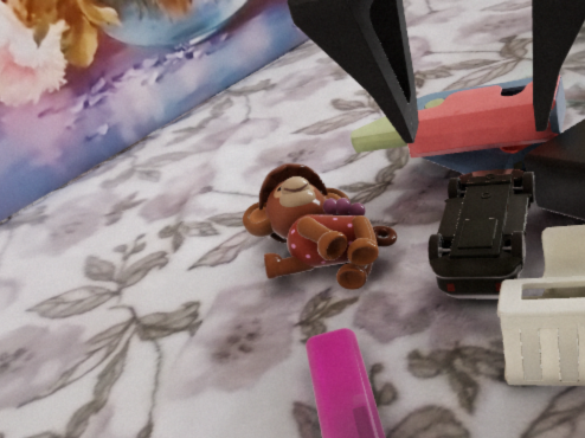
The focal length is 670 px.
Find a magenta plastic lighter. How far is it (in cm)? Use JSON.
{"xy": [335, 352], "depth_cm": 25.2}
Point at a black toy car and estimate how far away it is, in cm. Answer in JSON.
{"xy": [461, 268], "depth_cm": 25.1}
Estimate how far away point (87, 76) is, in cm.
50.3
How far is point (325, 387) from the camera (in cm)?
23.8
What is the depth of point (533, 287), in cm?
23.0
